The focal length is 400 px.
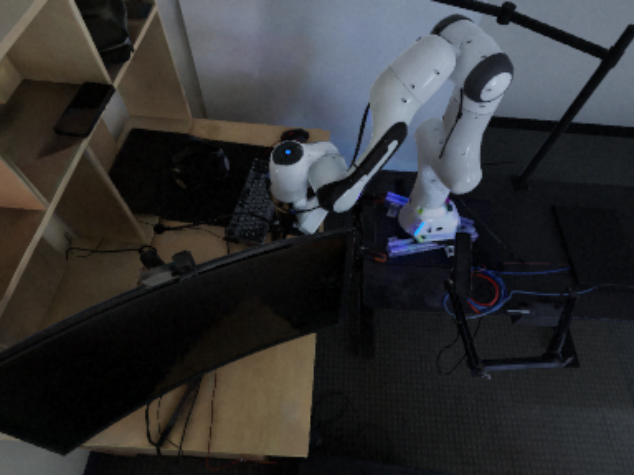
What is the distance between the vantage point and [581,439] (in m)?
1.811

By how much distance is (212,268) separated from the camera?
750 millimetres

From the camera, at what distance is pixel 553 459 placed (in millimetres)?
1765

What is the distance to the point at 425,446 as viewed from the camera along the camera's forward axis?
177.8 cm

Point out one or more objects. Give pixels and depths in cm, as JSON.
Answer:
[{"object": "black monitor", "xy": [10, 395], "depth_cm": 70.9}, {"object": "black headphones", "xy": [217, 165], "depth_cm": 146.3}, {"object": "webcam", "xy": [169, 271], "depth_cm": 69.3}]

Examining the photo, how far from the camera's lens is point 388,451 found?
5.784ft

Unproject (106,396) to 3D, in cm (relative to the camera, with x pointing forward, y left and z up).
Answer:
(88.5, 45.1, -34.2)

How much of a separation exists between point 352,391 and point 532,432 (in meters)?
0.844

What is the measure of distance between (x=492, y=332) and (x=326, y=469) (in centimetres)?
118.5

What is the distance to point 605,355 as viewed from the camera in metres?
2.021

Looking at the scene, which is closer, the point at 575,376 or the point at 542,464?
the point at 542,464

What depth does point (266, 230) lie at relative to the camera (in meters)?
1.414

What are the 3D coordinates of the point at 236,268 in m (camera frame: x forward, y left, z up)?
(0.782, 0.153, -0.058)

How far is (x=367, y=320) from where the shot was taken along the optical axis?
1.993 meters

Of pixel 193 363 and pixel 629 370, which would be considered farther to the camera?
pixel 629 370

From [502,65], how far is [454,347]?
61.64 inches

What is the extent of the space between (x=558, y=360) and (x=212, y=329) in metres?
0.849

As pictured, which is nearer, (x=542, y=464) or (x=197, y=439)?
(x=197, y=439)
